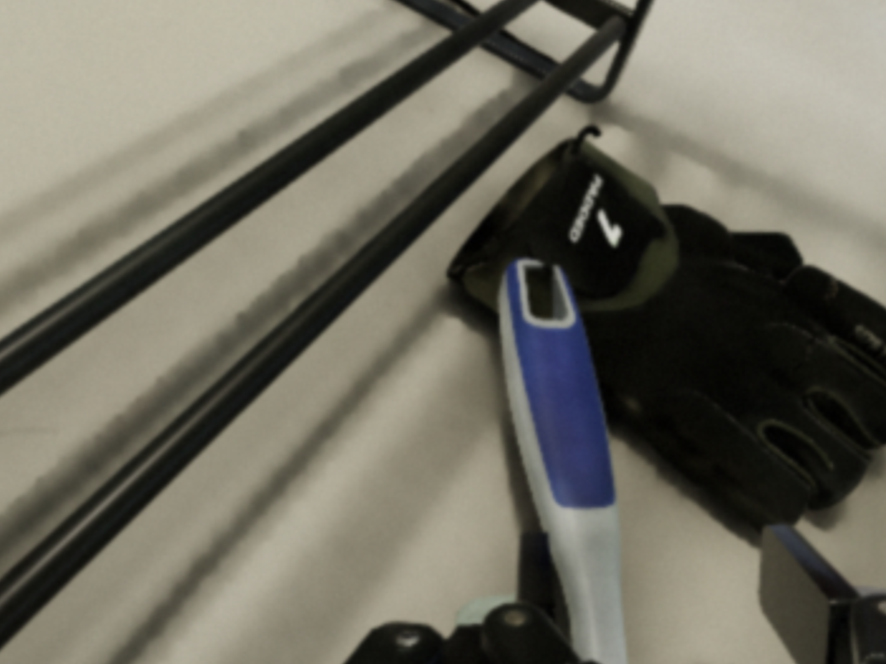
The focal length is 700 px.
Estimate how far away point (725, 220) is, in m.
0.332
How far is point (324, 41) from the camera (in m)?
0.328
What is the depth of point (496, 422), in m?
0.231
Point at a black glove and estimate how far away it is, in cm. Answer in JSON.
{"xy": [793, 362], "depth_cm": 24.1}
